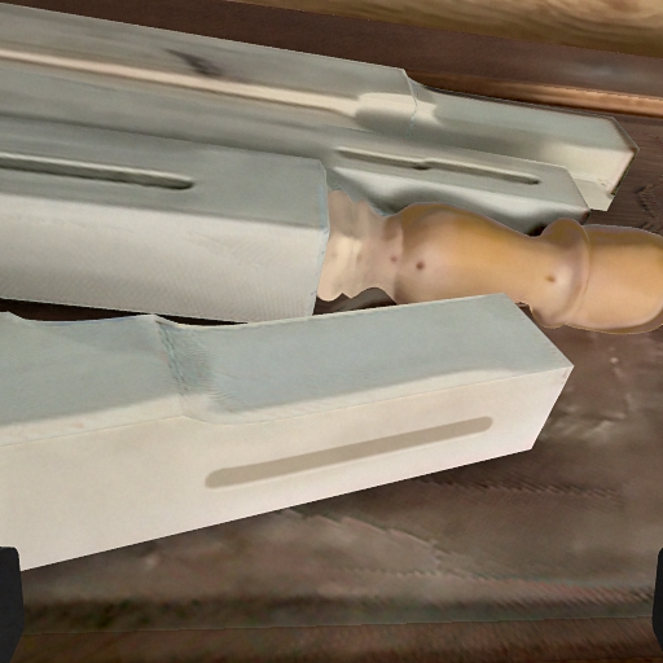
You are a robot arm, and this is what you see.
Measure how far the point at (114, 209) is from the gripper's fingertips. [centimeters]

24.2

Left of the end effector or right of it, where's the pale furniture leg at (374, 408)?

right

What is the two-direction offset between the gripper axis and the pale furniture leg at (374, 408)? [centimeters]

1.5 right; 1.6 down

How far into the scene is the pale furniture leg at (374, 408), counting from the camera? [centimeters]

24.7

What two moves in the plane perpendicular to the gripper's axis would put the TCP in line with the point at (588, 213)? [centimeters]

15.2 right; 5.7 up

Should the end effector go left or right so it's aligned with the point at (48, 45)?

left

